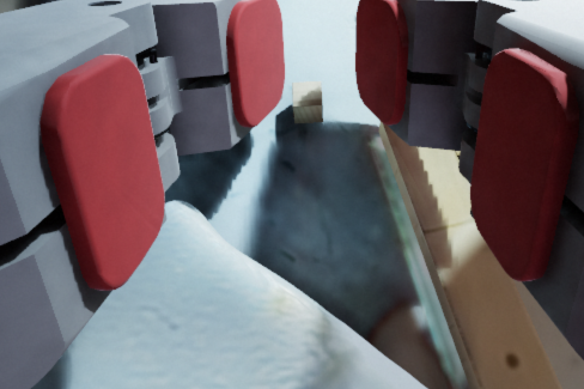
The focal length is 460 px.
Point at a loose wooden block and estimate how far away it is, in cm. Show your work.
Pixel: (308, 95)
Edges: (307, 81), (307, 123)
Apparent span = 123 - 81 = 42 px
True span ≈ 1.4 cm
Distance = focal length × true span / apparent span = 460 × 1.4 / 42 = 15.3 cm
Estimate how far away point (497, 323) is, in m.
0.114
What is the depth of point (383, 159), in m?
0.149
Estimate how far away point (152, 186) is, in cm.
7.3
